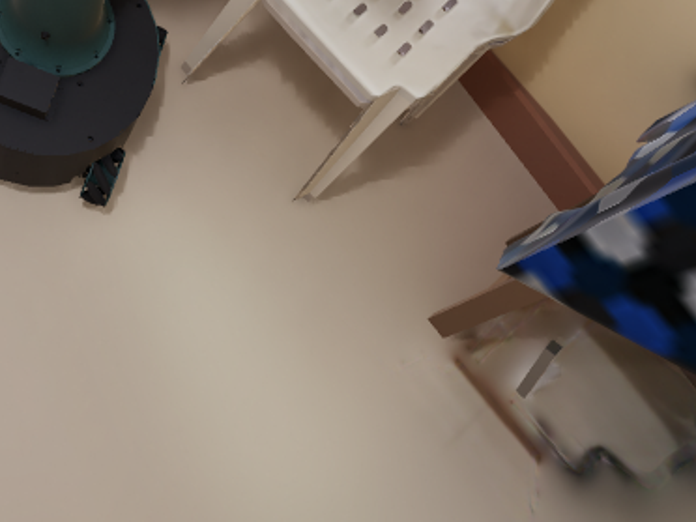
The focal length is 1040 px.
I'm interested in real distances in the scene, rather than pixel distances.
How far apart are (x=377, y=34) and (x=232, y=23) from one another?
33.6cm

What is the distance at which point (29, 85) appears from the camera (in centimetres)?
207.5

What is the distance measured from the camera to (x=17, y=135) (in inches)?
81.98

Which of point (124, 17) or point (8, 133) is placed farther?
point (124, 17)

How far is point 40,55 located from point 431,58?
2.589 feet

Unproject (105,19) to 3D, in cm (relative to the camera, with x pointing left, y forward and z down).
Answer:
(50.8, 218.7, -50.6)

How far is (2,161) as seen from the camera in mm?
2151

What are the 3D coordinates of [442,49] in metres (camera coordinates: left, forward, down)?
(-0.188, 2.133, -0.423)

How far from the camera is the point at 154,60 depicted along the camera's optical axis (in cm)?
223.1

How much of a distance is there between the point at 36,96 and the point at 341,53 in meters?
0.61

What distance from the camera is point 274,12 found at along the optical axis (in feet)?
6.80

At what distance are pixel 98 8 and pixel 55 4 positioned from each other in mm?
102

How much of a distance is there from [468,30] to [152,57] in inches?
26.18

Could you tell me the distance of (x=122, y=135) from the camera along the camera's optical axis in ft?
7.24

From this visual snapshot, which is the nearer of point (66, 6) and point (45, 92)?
point (66, 6)

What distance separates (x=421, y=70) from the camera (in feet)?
6.88

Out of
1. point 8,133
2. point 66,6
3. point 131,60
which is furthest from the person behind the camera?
point 131,60

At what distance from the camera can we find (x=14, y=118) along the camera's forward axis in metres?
2.09

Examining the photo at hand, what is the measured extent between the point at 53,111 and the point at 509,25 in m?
0.94

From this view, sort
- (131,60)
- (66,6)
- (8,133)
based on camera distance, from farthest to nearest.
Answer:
(131,60) > (8,133) > (66,6)

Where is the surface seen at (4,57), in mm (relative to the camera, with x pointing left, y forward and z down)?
(699, 2111, -416)

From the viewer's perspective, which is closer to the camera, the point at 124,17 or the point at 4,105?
the point at 4,105

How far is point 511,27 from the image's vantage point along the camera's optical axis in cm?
216.3
